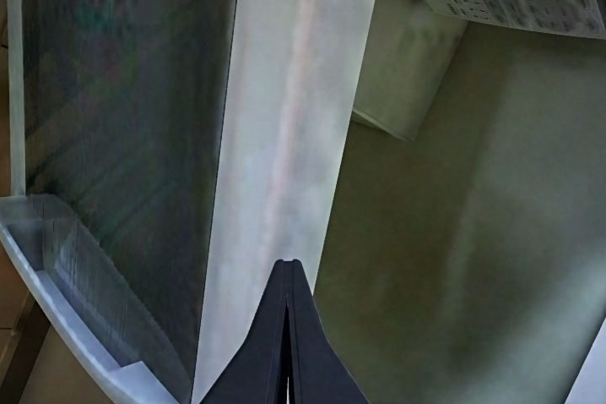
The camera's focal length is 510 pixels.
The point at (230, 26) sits 0.084 metres from the gripper's fingertips.
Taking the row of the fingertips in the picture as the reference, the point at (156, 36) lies above it.
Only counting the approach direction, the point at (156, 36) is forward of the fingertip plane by 0.093 metres.
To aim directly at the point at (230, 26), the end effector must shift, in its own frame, up.
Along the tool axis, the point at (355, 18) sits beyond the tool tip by 0.053 metres.
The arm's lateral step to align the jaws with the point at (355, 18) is 0.019 metres right.
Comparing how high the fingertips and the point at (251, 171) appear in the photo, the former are lower.
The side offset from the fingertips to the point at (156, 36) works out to 0.050 metres left.
